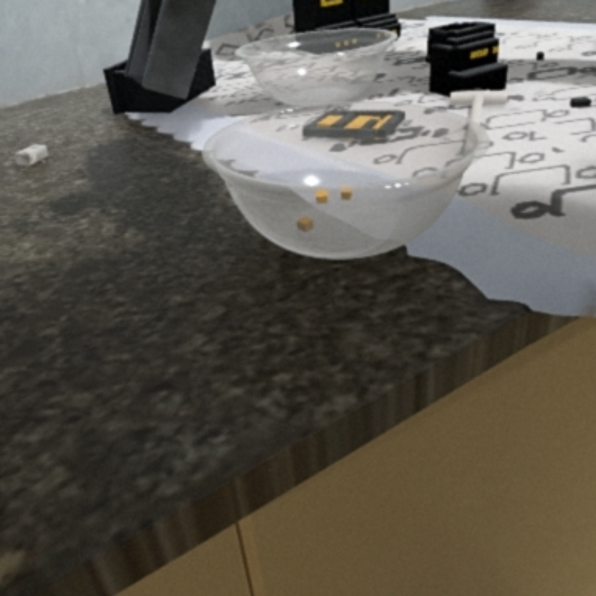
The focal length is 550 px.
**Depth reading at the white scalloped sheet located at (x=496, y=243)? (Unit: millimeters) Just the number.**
298

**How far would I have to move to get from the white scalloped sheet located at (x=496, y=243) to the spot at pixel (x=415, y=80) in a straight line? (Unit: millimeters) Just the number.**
334

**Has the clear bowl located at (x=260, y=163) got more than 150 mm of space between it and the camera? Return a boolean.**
true

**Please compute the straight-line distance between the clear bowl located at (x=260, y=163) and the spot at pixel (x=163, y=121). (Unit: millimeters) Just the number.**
240

